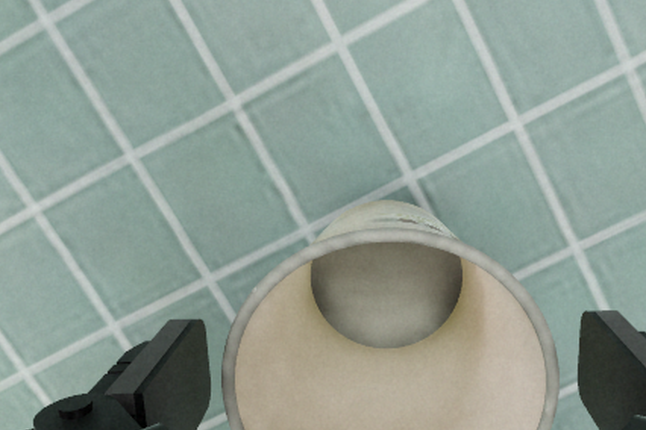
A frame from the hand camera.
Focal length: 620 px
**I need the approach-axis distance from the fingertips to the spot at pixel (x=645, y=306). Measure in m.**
0.063

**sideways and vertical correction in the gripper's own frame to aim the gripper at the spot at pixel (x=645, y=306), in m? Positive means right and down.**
(+0.088, +0.015)

